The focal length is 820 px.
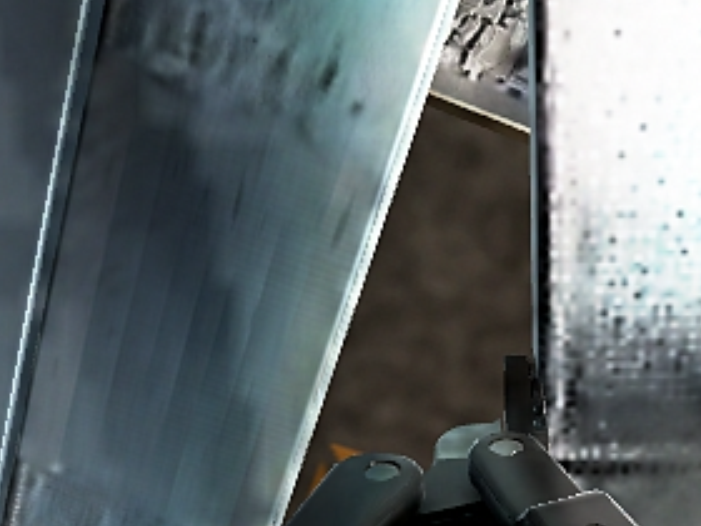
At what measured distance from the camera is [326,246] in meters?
0.217

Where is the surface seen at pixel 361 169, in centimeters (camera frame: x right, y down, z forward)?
(0.4, -2.3, 21.0)

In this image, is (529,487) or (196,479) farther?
(196,479)

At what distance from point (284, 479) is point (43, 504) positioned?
71 millimetres

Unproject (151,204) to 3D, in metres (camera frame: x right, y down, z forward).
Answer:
(-0.049, -0.014, 0.222)

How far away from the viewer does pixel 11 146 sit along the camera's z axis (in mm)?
224

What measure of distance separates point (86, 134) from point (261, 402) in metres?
0.081

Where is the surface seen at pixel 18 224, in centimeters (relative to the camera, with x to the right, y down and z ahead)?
(-8.2, -0.9, 22.9)

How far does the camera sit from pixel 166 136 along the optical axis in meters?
0.216

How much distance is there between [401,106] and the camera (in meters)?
0.204

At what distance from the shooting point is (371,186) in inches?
8.31

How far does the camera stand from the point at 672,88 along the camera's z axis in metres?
0.126

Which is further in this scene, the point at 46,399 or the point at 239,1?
the point at 46,399

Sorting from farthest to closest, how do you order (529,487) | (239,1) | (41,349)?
(41,349) > (239,1) > (529,487)

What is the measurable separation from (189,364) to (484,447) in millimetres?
129

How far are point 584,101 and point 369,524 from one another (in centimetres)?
7.4

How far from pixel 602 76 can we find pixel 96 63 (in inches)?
5.21

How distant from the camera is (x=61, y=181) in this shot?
0.229 metres

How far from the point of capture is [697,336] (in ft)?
0.447

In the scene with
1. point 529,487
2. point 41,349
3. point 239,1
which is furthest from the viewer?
point 41,349

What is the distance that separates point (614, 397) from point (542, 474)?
38 mm

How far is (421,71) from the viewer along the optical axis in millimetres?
202

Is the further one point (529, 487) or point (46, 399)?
point (46, 399)
